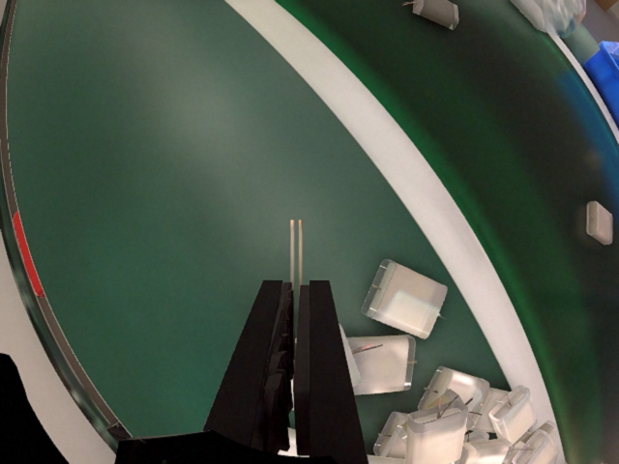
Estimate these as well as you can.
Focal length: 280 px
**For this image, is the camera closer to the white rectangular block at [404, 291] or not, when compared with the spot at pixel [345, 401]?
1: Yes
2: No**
2

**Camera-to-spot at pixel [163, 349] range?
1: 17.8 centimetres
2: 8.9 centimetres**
1

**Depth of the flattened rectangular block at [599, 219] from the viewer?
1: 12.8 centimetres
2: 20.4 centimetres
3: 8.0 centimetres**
2

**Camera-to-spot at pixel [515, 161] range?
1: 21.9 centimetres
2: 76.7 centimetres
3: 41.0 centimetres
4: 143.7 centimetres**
1

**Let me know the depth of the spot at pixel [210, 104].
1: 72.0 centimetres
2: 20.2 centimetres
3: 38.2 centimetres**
2

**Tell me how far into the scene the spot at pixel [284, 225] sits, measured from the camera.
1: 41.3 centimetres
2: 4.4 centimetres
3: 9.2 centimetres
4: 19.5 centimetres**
4

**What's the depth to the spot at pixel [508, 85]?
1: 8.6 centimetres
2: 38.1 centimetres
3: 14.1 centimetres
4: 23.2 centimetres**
4

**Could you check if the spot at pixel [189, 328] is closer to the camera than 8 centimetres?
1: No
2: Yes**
1

